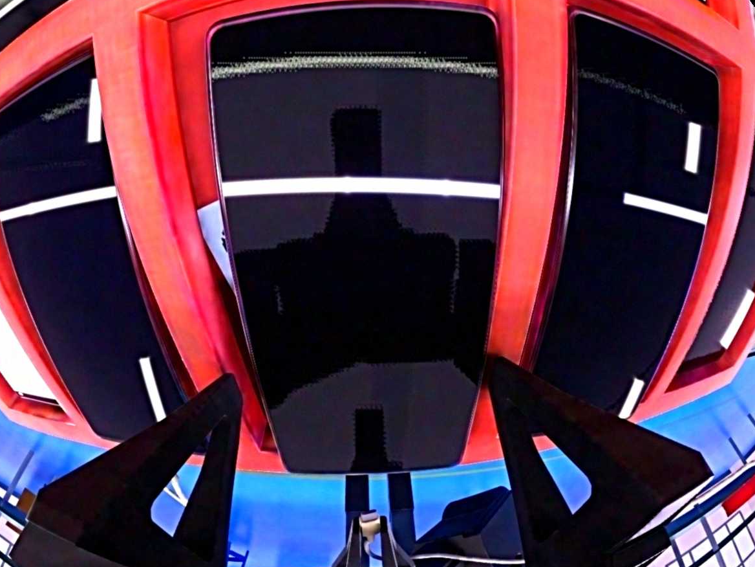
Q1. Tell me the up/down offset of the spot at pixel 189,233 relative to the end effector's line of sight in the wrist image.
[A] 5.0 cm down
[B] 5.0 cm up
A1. B

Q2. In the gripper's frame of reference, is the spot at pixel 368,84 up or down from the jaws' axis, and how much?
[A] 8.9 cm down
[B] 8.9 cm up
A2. B

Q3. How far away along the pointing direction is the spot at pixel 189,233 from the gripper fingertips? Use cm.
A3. 0.9 cm

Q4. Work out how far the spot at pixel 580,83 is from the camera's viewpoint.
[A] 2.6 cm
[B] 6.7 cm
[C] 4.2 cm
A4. B

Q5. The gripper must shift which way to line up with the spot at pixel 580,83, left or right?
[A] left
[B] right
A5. B

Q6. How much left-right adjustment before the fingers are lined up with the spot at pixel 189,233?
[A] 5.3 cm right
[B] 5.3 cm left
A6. B

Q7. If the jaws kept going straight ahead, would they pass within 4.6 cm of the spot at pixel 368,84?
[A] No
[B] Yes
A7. A

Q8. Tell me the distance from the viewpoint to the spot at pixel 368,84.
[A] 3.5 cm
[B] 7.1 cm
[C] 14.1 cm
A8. B

